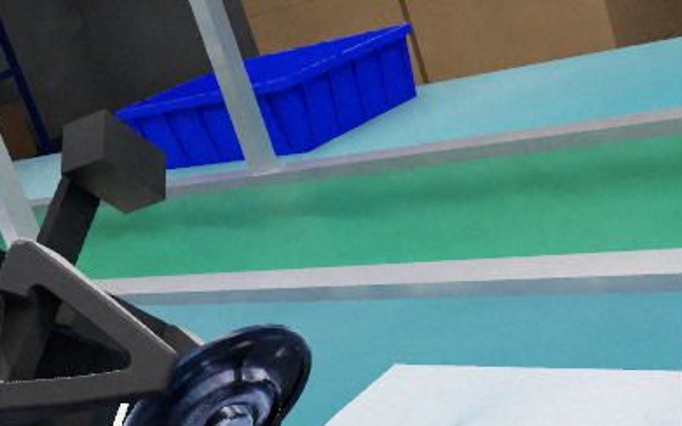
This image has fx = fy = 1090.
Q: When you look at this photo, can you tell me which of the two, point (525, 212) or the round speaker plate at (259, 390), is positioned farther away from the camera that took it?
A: Point (525, 212).
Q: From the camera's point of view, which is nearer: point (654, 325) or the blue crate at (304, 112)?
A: Point (654, 325).
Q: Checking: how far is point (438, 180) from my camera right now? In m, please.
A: About 1.267 m.
